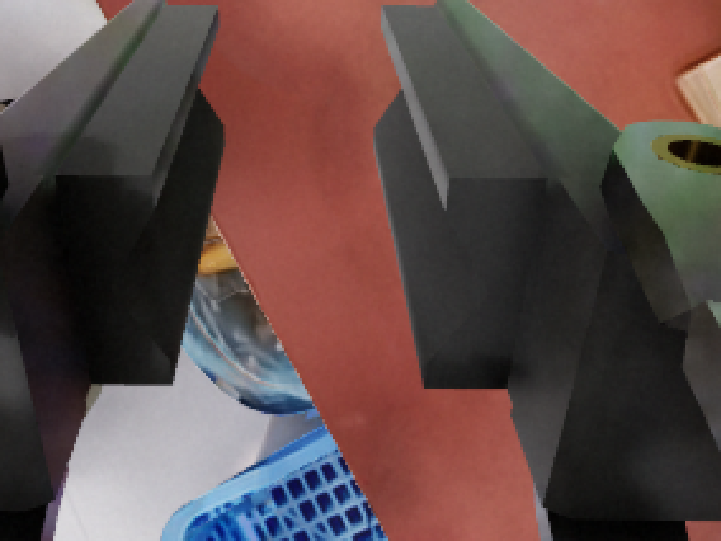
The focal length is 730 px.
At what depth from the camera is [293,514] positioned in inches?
33.53

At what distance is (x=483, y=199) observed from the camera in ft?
0.190

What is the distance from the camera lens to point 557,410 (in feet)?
0.185

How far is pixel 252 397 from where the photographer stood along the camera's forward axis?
72.1cm

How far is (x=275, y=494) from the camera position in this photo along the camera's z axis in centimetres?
84.9

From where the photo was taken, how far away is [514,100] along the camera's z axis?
2.70 inches

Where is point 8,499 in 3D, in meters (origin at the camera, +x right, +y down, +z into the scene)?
(-0.027, 0.017, 0.055)

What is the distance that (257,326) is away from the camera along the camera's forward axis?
74.6 centimetres

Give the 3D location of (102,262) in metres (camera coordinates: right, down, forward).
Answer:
(-0.022, -0.001, 0.059)

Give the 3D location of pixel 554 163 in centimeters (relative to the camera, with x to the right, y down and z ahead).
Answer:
(1.5, -0.8, 5.8)

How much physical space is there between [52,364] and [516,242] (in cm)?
3.8

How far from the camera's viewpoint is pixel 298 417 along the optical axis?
0.989m

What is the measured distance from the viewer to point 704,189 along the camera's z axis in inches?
1.75
